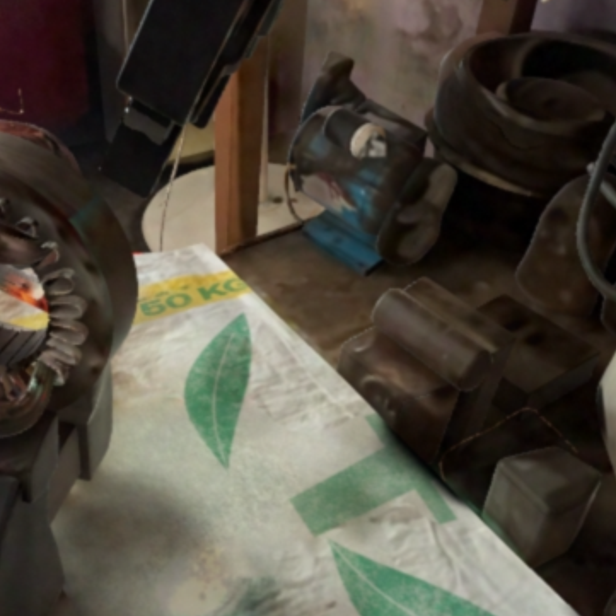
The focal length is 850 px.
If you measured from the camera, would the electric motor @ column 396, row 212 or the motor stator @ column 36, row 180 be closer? That's the motor stator.
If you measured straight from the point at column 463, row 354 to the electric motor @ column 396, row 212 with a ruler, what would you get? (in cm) Best guess: 32.1 centimetres.
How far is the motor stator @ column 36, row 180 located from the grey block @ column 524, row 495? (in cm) approx 45.3 centimetres
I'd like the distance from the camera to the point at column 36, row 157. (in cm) That's 40.9 centimetres.
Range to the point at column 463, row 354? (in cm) I'd say 69.6 centimetres.
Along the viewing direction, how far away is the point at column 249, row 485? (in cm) Roughly 62.3 centimetres.
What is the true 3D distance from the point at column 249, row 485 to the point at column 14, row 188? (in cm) I get 31.1 centimetres.
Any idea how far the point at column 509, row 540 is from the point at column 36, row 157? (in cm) My estimate is 49.7 centimetres.
